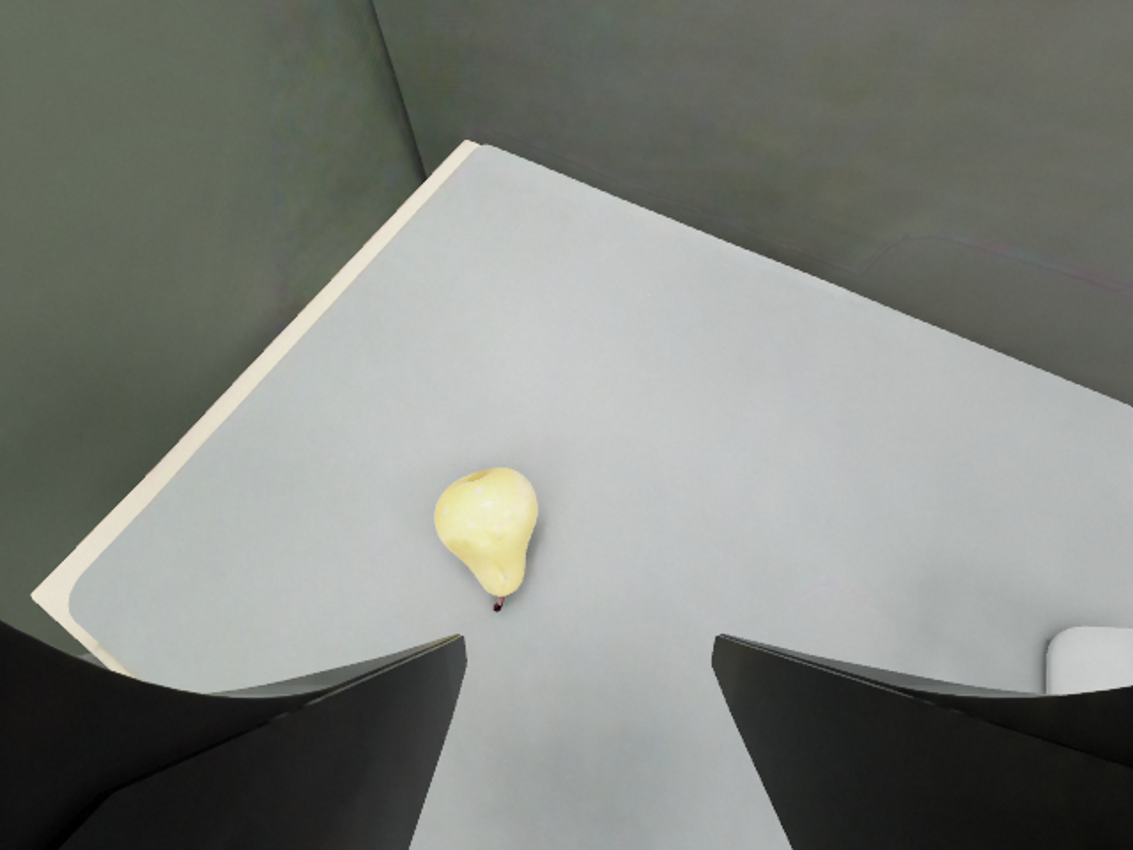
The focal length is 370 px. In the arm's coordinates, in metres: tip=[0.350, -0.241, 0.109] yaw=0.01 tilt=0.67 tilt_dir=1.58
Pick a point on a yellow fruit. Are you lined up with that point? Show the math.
Yellow fruit: pixel (507, 503)
Spot straight below the gripper: (576, 590)
Error right in the image: about -0.045 m
Error up in the image: about 0.057 m
Image right, in the arm's axes = (cos(yaw), sin(yaw)) = (cos(0.01), sin(0.01)) = (1.000, 0.010)
Image up, in the arm's axes = (-sin(yaw), cos(yaw)) = (-0.010, 1.000)
Move = error right * image right + error up * image up = -0.045 * (1.000, 0.010) + 0.057 * (-0.010, 1.000) = (-0.046, 0.057) m
Target = tip + move = (0.350, -0.241) + (-0.046, 0.057) = (0.304, -0.184) m
Distance to move = sqrt((-0.046)^2 + 0.057^2) = 0.073 m
Lined up (within 0.02 m)? 0.073 >= 0.02, so no
